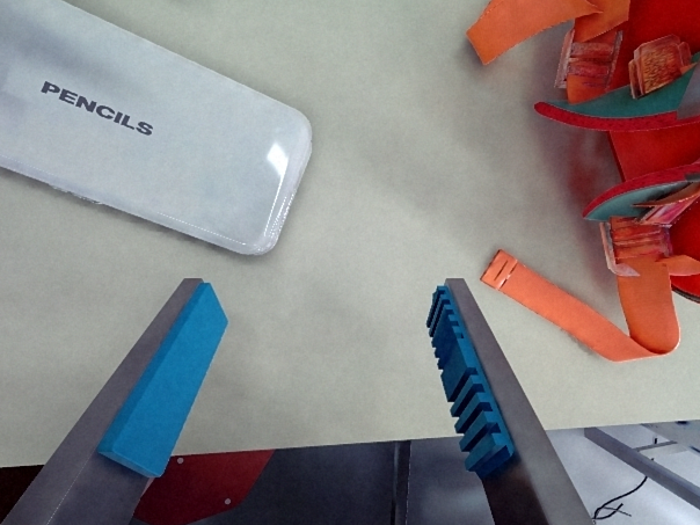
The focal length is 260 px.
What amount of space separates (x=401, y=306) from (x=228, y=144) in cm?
14.4

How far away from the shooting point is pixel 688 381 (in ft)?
0.714

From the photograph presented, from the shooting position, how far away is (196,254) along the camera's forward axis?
16.3 cm

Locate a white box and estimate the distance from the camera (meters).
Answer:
(161, 114), 0.134 meters

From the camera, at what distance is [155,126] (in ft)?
0.438

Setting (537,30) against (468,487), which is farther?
(468,487)

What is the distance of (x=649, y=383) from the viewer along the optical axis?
21.2cm

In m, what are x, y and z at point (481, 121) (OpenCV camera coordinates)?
(0.096, -0.103, 0.192)

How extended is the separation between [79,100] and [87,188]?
4.3cm

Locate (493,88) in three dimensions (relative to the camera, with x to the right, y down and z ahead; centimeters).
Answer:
(10.5, -12.8, 19.3)

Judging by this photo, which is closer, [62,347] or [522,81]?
[62,347]

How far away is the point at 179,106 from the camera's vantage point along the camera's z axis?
135mm

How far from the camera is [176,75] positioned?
0.135m

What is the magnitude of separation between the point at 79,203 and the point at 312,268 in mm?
142

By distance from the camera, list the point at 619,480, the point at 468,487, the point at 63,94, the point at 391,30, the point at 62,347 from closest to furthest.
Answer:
the point at 63,94 < the point at 62,347 < the point at 391,30 < the point at 468,487 < the point at 619,480

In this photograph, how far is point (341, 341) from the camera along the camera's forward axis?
176 millimetres

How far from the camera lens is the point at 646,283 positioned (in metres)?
0.169

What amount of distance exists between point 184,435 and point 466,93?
0.297 metres
